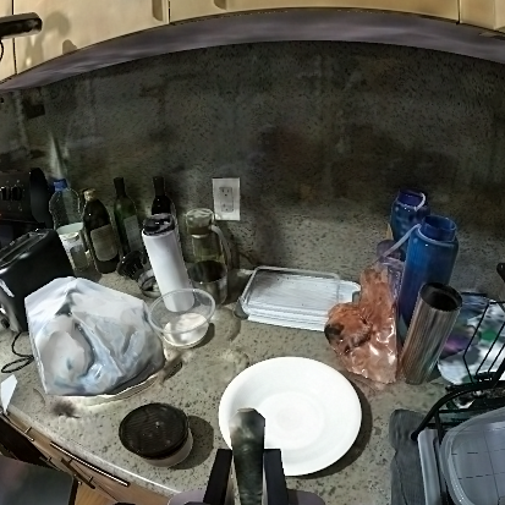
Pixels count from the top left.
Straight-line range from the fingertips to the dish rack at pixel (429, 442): 39.8 cm.
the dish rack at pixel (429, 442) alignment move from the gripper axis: Right by 25.1 cm; down by 17.4 cm.
